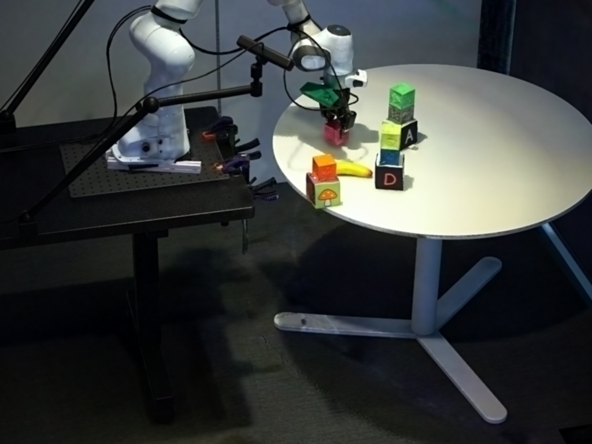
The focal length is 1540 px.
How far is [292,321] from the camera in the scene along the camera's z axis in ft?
16.742

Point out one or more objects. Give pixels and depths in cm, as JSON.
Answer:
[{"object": "lime green block", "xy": [388, 141], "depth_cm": 437.5}, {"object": "magenta block", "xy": [333, 130], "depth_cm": 461.8}, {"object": "yellow banana", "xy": [340, 167], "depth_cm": 449.6}, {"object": "grey block", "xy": [393, 111], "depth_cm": 460.7}, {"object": "soft block", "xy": [386, 178], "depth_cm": 442.8}, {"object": "red orange block", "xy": [320, 168], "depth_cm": 431.8}]

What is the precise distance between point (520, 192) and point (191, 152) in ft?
3.163

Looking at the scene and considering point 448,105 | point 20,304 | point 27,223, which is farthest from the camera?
point 20,304

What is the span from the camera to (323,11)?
5477 millimetres

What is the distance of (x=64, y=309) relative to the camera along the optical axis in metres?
5.189

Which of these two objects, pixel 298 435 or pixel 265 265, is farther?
pixel 265 265

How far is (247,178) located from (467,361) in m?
1.032

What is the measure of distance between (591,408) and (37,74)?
6.492 feet

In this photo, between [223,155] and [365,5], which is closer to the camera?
[223,155]

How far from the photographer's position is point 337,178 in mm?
4353

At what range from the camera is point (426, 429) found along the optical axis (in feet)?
15.424

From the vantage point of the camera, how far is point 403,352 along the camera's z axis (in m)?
5.010

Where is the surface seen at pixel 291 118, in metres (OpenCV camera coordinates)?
(-0.013, -0.320, 4.786)

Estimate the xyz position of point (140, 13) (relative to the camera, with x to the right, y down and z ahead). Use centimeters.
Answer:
(-53.4, -71.9, 530.6)

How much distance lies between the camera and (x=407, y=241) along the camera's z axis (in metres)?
5.537

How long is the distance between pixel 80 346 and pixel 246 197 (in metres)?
0.995

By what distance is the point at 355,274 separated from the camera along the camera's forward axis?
5368 millimetres
